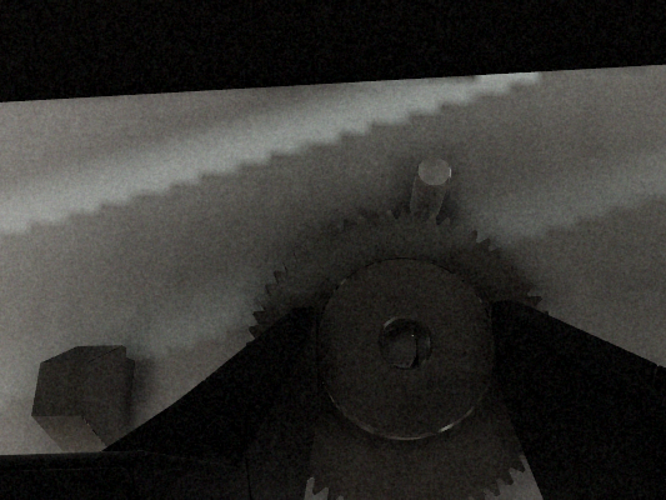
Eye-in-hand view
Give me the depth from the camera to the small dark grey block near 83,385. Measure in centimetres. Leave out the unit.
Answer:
10.7
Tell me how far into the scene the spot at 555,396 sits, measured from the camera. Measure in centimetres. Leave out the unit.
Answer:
8.1
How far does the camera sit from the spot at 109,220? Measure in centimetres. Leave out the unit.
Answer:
14.6
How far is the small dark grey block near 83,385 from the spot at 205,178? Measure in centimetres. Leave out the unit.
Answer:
6.3
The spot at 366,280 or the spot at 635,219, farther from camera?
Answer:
spot at 635,219
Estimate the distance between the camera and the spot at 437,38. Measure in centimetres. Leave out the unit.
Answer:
16.9
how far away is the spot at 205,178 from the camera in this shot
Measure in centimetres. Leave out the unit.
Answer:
14.9
